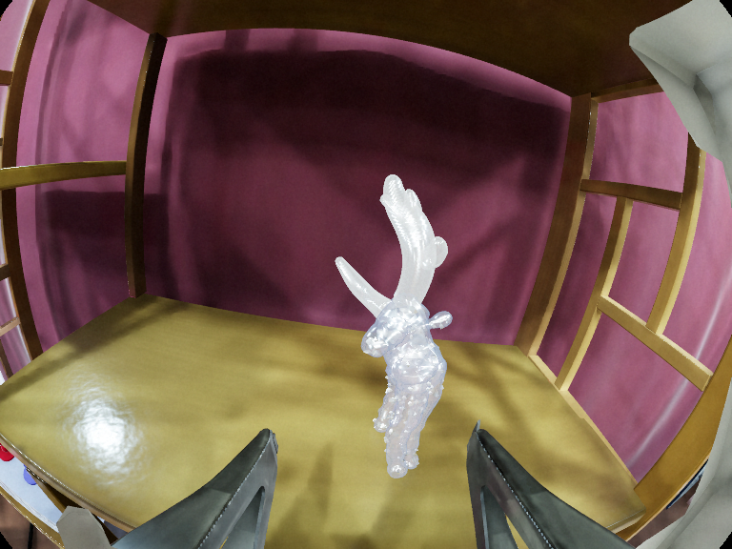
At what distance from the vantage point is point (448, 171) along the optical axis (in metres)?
0.30

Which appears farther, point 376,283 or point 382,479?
point 376,283

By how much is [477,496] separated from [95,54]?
574 mm

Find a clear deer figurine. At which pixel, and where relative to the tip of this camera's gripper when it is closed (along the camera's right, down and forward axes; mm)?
[423, 376], offset (20, -17, 22)

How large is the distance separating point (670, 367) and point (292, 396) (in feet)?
2.17

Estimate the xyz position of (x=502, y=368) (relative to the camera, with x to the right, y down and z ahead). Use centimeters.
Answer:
(13.5, 9.2, 27.3)

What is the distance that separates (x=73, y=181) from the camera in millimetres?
285

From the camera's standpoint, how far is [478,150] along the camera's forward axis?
0.29 metres

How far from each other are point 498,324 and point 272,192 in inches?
11.96

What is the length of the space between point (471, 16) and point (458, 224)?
0.21 metres

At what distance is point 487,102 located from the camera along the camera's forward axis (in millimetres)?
276

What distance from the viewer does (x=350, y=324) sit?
34.6cm

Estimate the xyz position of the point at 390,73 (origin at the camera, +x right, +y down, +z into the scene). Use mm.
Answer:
(24, -198, 259)

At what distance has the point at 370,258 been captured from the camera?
0.33m

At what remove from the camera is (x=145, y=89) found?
0.700ft

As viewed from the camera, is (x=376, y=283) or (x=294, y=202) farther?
(x=376, y=283)

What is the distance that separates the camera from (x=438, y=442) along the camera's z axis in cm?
17.3

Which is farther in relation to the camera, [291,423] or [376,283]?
[376,283]
